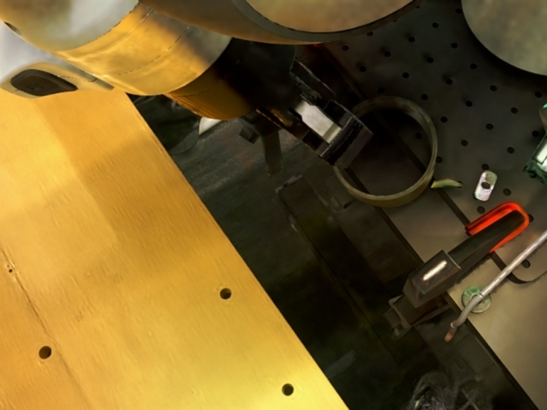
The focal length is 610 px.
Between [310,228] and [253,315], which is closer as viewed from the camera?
[253,315]

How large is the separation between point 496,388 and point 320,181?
578 millimetres

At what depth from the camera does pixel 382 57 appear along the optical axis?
1.672 feet

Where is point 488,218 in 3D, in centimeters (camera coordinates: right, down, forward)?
(15.9, 1.0, 44.2)

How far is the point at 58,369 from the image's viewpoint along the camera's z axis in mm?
434

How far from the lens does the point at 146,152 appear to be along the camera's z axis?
0.491 metres

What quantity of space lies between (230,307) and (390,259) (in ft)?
3.045

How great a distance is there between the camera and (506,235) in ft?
1.403

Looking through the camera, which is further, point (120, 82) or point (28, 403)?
point (28, 403)

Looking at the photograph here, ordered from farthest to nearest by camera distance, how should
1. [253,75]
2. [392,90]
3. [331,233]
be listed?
[331,233] > [392,90] > [253,75]

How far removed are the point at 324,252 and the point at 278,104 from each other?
944 mm

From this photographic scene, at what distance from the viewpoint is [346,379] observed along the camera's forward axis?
1.238m

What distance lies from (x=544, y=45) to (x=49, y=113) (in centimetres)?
39.1

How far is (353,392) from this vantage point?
1.227 m

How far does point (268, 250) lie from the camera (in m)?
1.354

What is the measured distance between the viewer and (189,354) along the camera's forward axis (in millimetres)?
429

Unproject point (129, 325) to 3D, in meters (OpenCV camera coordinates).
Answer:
(-0.102, 0.086, 0.441)

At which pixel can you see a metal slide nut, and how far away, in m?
(488, 179), 0.455 m
